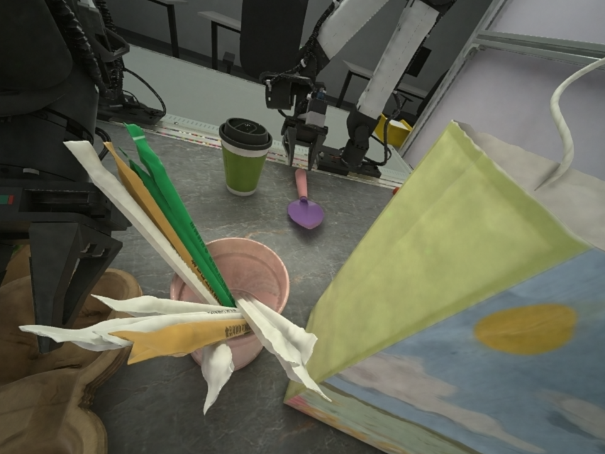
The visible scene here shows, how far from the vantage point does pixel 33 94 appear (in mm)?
132

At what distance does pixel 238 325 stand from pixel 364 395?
0.091 m

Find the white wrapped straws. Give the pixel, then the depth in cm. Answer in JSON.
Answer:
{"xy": [301, 374], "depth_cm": 7.8}

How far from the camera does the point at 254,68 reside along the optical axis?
1737 millimetres

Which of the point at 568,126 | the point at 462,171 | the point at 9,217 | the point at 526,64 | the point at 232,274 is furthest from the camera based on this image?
the point at 526,64

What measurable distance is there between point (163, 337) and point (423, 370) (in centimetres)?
10.5

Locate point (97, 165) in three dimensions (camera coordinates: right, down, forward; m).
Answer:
(-0.116, -0.035, 0.120)

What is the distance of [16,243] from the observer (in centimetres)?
15.6

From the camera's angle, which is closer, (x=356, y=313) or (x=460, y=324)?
(x=460, y=324)

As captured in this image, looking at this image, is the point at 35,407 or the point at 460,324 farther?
the point at 35,407

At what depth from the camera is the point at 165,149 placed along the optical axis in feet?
1.527

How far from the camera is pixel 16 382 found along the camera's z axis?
143 millimetres

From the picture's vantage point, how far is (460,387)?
0.306ft

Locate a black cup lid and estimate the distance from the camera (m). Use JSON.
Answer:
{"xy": [241, 134], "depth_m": 0.336}

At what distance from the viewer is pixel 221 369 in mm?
76

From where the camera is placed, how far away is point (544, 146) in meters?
0.447

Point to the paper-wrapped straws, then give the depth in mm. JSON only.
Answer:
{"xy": [144, 224], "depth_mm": 139}

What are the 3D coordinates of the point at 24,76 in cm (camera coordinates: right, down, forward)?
(-15.8, -8.6, 12.1)

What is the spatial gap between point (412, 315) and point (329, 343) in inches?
3.83

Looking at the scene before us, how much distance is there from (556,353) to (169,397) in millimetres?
279
